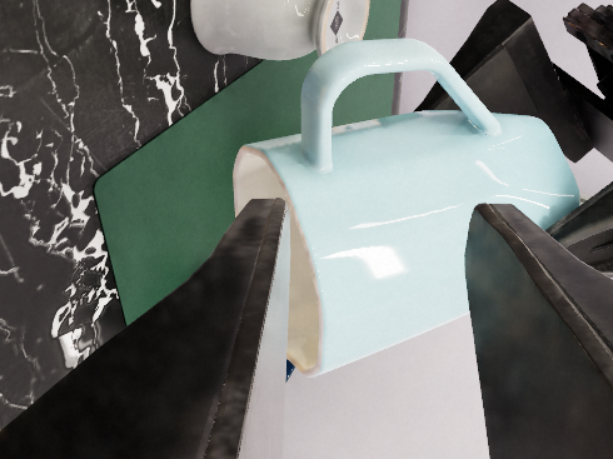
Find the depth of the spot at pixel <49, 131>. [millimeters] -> 426 millimeters
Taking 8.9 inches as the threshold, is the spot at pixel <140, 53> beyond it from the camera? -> Yes
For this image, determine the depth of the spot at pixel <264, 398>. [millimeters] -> 77 millimeters
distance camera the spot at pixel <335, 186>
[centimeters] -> 23.1 centimeters
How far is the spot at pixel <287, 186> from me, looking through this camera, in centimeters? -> 22.7 centimeters
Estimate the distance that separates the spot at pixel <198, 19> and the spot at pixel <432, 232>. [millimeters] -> 321 millimeters
